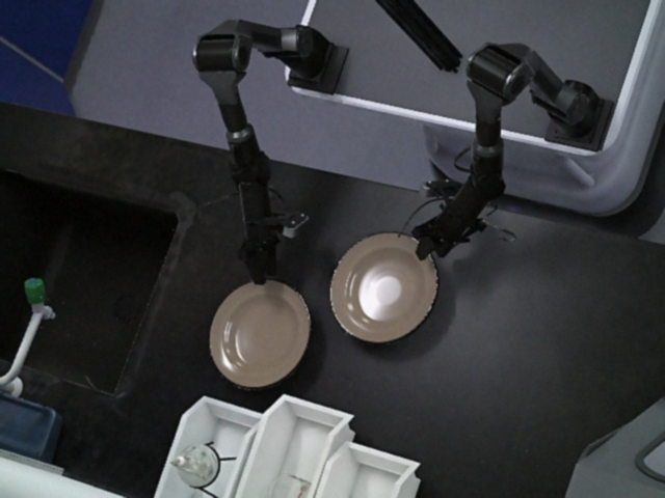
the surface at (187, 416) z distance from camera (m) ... 3.4
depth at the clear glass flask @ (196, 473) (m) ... 3.3
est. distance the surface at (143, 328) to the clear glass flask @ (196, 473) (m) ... 0.4
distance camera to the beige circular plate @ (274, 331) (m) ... 3.5
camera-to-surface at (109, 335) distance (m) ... 4.1
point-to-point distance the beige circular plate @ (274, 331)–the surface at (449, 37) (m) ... 0.7
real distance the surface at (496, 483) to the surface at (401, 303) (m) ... 0.4
